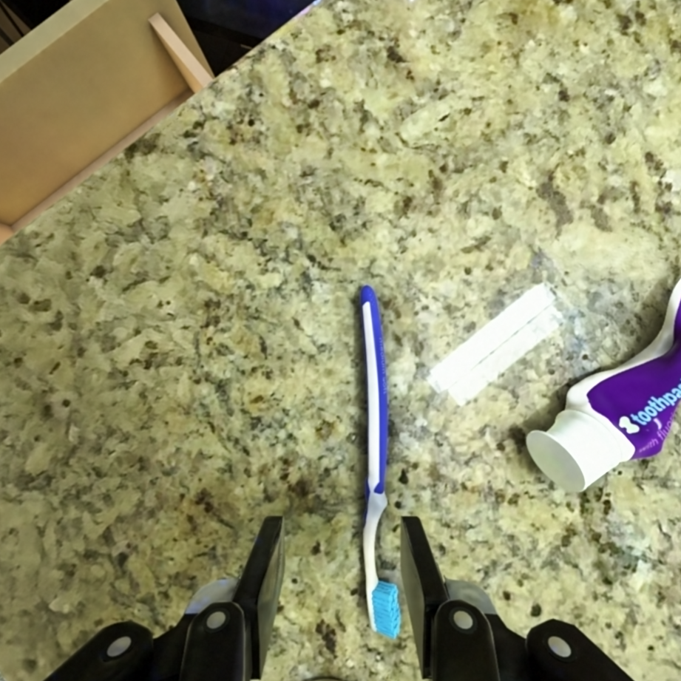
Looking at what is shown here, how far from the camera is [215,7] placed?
31.3 centimetres

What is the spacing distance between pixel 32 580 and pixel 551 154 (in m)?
0.379

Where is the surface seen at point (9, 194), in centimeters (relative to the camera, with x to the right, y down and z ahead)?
(-31.2, -13.8, 31.4)

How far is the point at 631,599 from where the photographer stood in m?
0.180

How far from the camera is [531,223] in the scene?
0.185 m

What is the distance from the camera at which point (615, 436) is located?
15.2 centimetres

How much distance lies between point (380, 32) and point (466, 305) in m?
0.171

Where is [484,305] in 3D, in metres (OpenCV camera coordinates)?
(0.082, -0.021, 0.185)

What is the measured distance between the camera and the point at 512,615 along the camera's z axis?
18.2cm

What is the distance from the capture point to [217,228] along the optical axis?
0.627 ft

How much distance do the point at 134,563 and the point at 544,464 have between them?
227 mm

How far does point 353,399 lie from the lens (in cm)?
18.7

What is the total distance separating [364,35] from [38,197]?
0.351m

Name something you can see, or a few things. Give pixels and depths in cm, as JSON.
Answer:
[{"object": "purple toothpaste tube", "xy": [594, 431], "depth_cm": 15.4}, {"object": "blue toothbrush", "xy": [382, 602], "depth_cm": 17.0}]

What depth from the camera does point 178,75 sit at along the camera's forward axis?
1.049 feet
